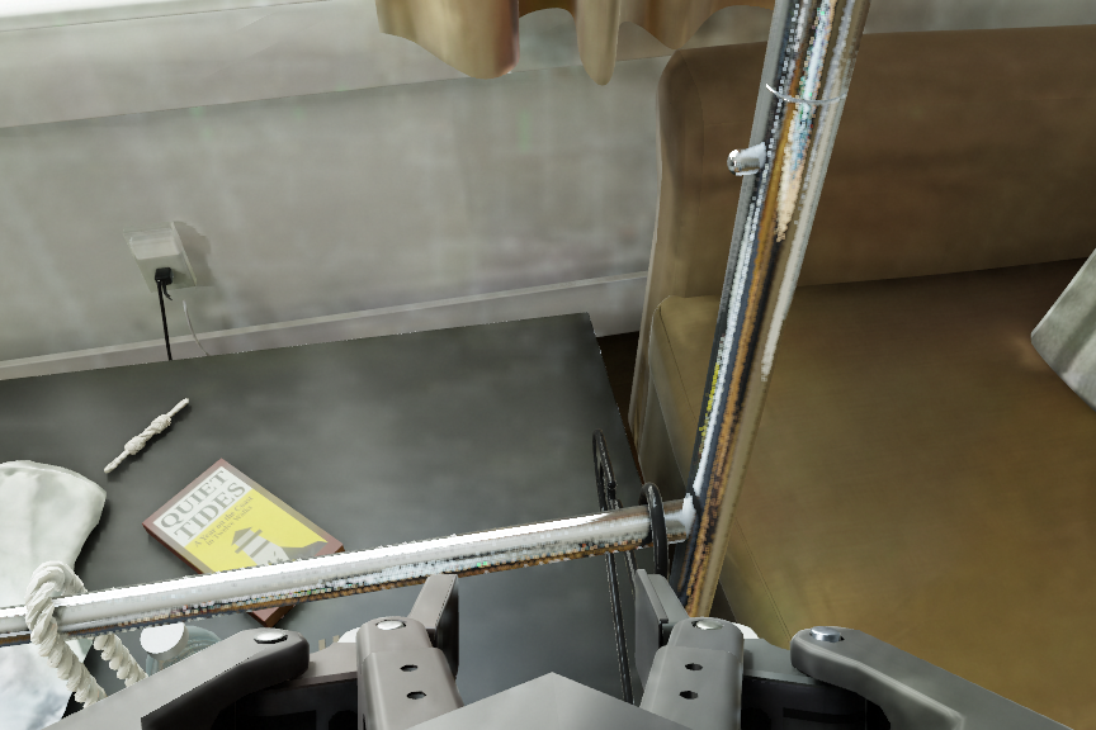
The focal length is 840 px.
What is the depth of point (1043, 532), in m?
0.875
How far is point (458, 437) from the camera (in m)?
0.974
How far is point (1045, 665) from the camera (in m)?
0.767
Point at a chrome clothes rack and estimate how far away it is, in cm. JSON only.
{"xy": [795, 98], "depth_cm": 23.4}
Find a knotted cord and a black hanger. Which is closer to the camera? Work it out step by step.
Knotted cord: at (161, 422), depth ≈ 97.8 cm
Black hanger: at (657, 521), depth ≈ 39.6 cm
Compare the depths: 39.6 < 97.8
Answer: black hanger
